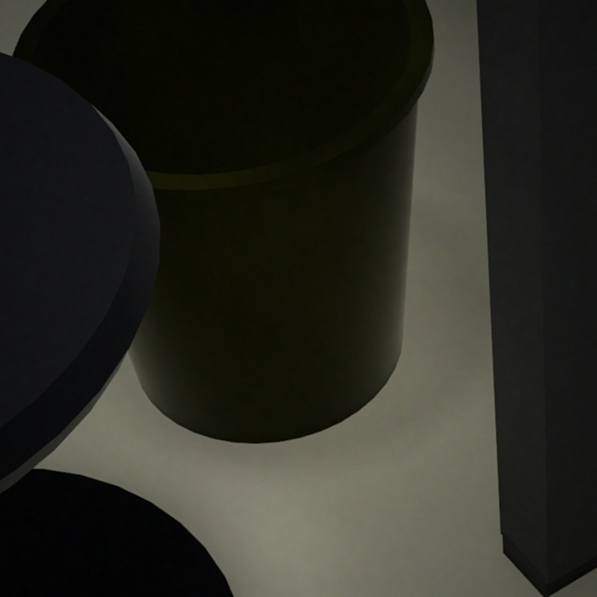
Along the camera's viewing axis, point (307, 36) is 1.47 m out.
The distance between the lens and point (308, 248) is 1.31 m.
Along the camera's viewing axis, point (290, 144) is 1.55 m out.
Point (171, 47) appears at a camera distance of 1.48 m.
